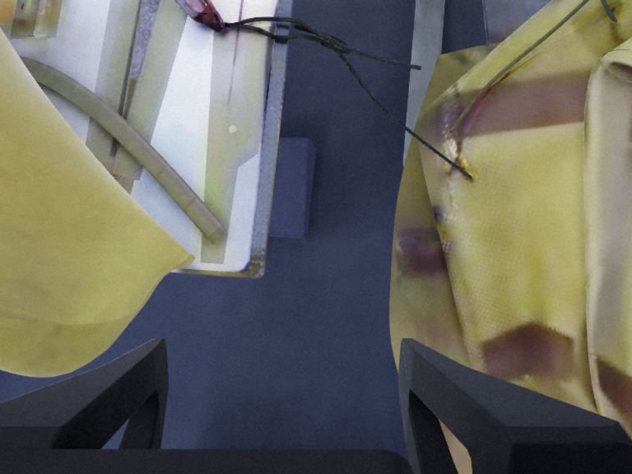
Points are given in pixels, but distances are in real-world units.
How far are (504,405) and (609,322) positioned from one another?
62.3 centimetres

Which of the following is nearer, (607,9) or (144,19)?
(144,19)

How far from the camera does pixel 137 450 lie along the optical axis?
0.102 metres

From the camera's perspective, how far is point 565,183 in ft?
2.306

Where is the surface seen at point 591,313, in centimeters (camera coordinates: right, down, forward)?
(25.5, 7.1, 69.0)

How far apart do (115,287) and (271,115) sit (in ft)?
0.614

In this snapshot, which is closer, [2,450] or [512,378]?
[2,450]

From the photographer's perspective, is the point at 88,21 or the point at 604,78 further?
the point at 604,78

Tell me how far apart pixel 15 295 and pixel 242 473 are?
29.3cm

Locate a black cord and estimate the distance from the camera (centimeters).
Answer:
(350,67), 61.9 centimeters

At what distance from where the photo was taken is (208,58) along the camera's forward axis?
0.571m

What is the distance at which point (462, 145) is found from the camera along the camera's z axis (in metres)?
0.753

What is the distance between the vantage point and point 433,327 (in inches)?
32.00

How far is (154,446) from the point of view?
6.53 inches

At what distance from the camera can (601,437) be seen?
0.353 ft

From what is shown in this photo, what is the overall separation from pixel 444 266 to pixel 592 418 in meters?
0.699

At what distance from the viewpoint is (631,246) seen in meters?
0.676

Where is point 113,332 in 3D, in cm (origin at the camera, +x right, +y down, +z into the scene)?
(-13.3, 6.2, 47.3)
